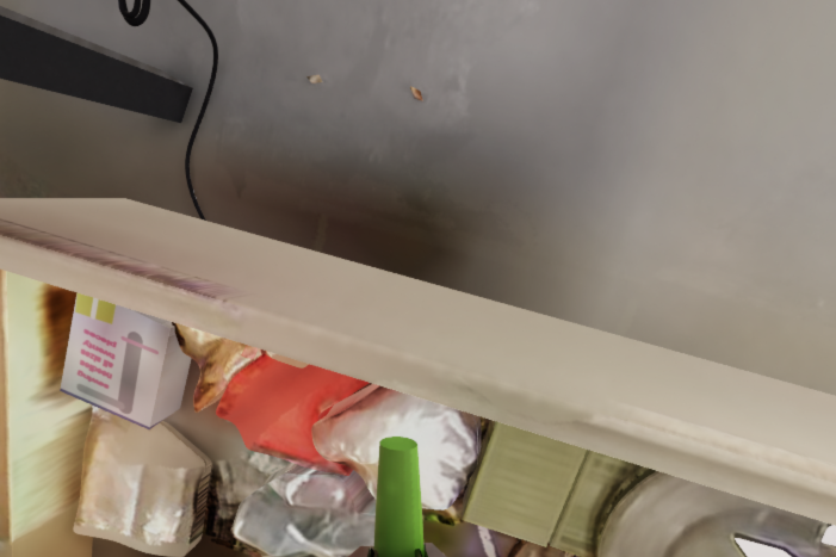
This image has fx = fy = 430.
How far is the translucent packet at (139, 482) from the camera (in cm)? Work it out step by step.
Actual span ≈ 9.2 cm
Edge pixels: (82, 471), (207, 496)
Span in the image = √((207 − 82)² + (496 − 471)²) = 127 px
Distance from the camera = focal length × actual span / span in the image = 430 × 9.2 / 127 = 31.1 cm
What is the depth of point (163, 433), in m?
0.314
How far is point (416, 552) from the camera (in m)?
0.120
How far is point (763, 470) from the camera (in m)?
0.162
